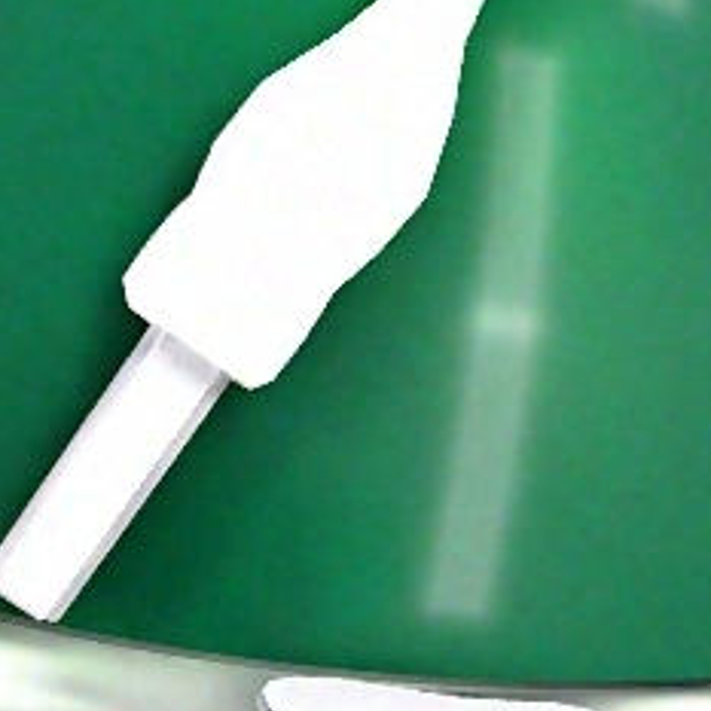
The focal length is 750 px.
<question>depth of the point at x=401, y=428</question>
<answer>About 180 millimetres from the camera.</answer>
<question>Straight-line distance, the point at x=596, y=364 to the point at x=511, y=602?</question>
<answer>Looks like 64 millimetres.</answer>
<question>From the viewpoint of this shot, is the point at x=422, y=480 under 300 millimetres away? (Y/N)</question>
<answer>Y</answer>
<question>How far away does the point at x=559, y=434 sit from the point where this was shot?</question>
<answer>Maybe 187 millimetres.</answer>
